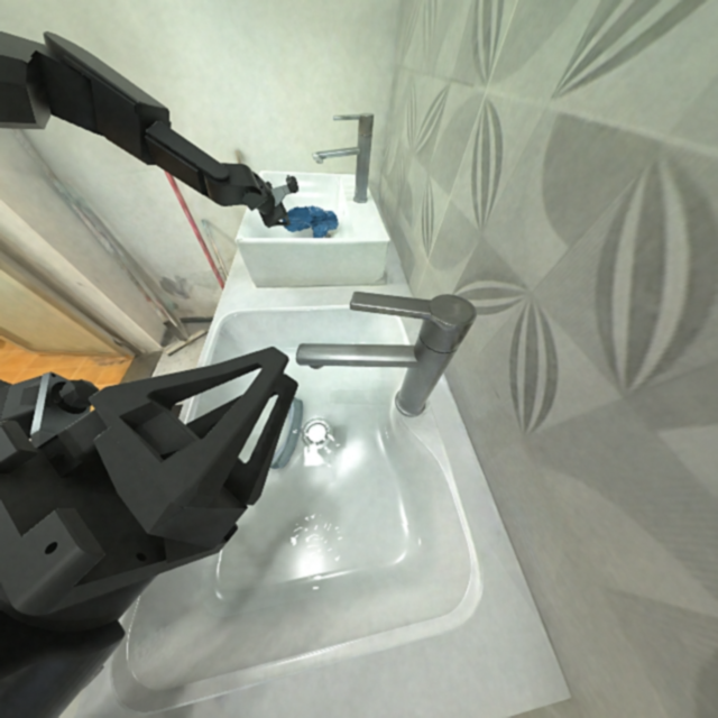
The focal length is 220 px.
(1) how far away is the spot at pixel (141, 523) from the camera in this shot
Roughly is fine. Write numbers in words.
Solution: Seven centimetres
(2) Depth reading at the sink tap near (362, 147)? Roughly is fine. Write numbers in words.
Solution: Sixty-four centimetres
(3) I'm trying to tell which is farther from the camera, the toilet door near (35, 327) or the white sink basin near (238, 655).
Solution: The toilet door
